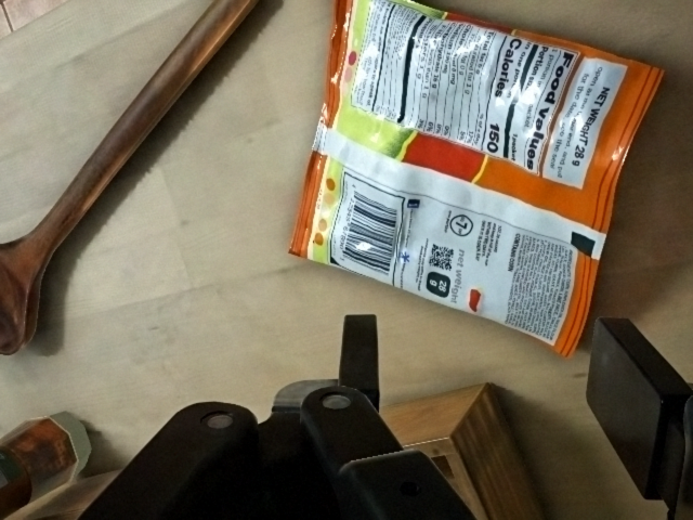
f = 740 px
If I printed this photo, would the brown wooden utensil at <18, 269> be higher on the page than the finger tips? Yes.
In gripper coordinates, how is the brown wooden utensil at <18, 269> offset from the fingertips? Left: 22.9 cm, then down: 7.4 cm, then forward: 26.0 cm.
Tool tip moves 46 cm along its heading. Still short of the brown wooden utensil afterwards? No.
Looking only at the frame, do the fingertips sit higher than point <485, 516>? Yes.
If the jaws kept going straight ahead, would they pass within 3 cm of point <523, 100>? No.
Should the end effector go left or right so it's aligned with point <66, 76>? Left.
